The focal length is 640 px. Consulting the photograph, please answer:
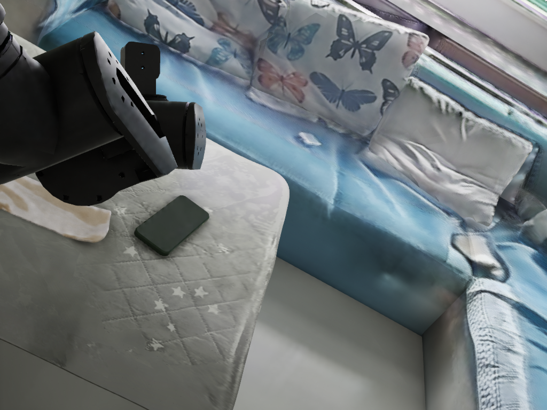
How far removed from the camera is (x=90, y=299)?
87.0 centimetres

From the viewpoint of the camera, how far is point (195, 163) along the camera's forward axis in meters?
0.724

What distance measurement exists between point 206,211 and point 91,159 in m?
0.614

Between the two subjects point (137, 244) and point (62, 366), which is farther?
point (137, 244)

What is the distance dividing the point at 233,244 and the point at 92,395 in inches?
15.48

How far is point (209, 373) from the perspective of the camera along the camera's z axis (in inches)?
34.40

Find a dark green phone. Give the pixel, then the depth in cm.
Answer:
(171, 218), 106.6 cm

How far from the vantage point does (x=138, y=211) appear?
1.057 metres

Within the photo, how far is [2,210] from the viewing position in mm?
914

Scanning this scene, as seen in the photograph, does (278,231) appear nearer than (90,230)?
No

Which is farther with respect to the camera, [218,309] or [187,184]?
[187,184]

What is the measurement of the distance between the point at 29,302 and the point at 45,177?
336 millimetres

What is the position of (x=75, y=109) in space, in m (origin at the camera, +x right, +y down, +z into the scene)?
(-0.135, -0.065, 0.435)

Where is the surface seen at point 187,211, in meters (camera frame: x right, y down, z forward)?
(-0.149, 0.011, 1.102)

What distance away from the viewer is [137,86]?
851 millimetres

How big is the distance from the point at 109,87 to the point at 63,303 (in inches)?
19.19

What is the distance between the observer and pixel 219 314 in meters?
0.969

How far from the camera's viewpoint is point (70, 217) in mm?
963
